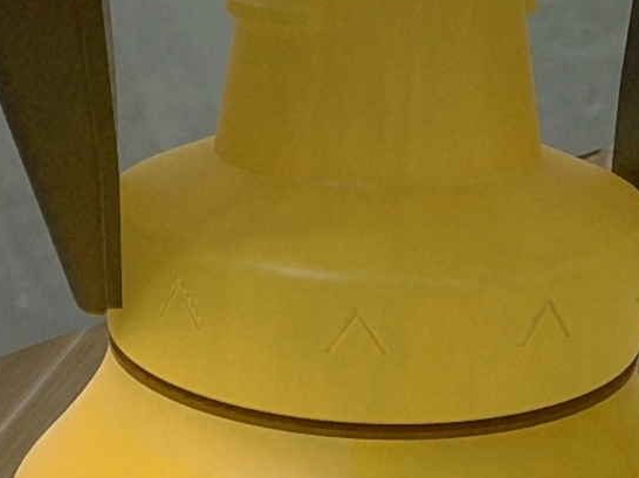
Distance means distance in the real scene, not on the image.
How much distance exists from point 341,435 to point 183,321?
13 mm

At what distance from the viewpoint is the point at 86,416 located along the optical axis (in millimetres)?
102

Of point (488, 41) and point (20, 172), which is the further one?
point (20, 172)

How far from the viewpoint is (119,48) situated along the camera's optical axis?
786 millimetres

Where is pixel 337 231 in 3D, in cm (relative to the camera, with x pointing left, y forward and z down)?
(-0.1, 8.7, 0.0)

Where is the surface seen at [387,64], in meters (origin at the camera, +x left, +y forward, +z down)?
(-0.004, 0.090, -0.011)

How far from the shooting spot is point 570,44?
720 mm

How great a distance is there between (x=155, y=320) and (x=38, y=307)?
80.7 cm

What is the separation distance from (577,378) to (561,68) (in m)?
0.65

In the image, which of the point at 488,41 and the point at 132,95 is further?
the point at 132,95

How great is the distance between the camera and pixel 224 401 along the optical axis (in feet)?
0.29

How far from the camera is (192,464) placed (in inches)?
3.58

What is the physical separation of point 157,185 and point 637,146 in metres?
0.04

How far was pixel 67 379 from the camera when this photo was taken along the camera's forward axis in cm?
78.3

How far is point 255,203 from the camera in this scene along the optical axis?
9.1cm

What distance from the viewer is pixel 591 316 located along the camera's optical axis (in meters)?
0.09

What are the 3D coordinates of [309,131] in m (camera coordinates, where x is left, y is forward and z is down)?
(0.001, 0.091, -0.007)

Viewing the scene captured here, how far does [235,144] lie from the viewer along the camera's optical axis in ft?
0.31
